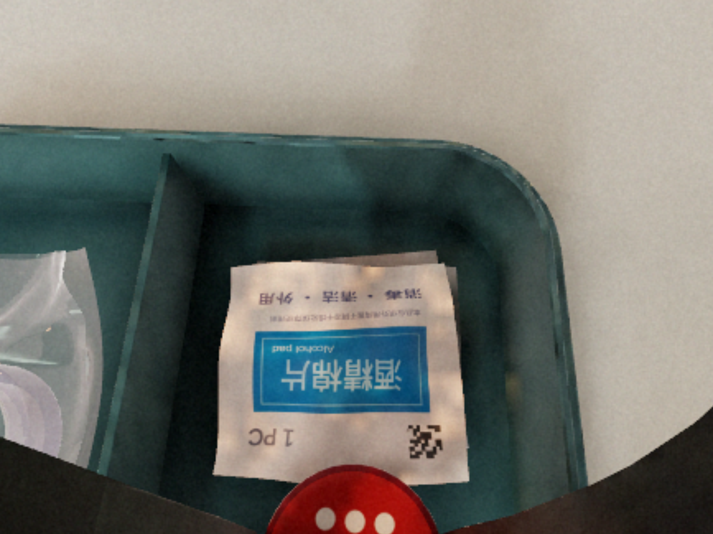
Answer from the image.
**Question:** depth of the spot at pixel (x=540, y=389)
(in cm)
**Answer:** About 9.0 centimeters from the camera.

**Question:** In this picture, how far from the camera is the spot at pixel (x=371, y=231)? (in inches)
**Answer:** About 4.8 inches.

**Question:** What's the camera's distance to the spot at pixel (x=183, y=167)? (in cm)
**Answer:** It's roughly 10.6 centimeters from the lens.

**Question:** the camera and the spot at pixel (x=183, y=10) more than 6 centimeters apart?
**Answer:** yes

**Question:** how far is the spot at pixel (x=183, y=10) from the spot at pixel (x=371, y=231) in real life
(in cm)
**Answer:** Looks like 9.3 centimeters.

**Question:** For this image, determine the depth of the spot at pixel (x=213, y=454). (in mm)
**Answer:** About 107 millimeters.

